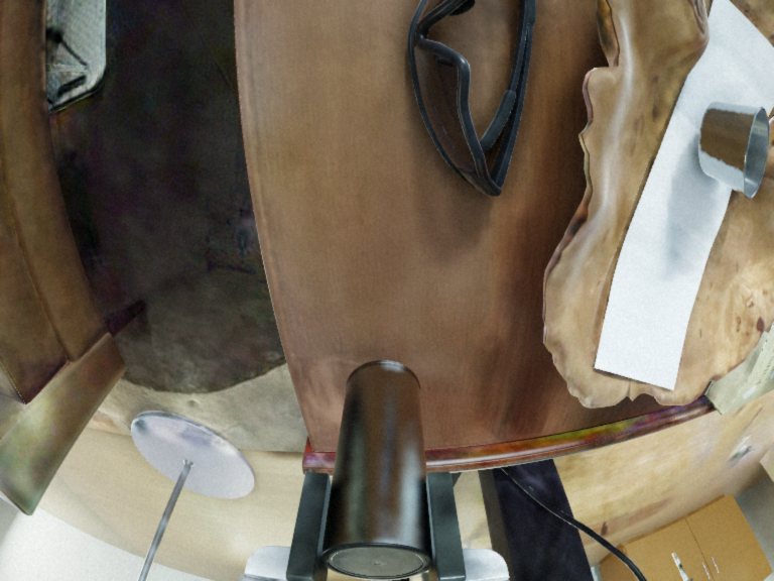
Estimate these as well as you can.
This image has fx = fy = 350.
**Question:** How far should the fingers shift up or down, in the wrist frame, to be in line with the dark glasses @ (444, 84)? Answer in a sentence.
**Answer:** Jog 12.4 cm up.

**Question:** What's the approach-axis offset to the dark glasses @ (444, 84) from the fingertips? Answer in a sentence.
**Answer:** The dark glasses @ (444, 84) are 7.3 cm ahead.

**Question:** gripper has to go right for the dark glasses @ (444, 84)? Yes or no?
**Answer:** yes

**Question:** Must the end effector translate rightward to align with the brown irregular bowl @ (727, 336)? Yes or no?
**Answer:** yes

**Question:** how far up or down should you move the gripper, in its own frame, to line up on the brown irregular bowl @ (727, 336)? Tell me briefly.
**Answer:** Just 0.6 cm up.

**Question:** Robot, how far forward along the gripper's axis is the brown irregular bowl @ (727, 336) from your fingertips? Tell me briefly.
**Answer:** About 6.5 cm along the axis.

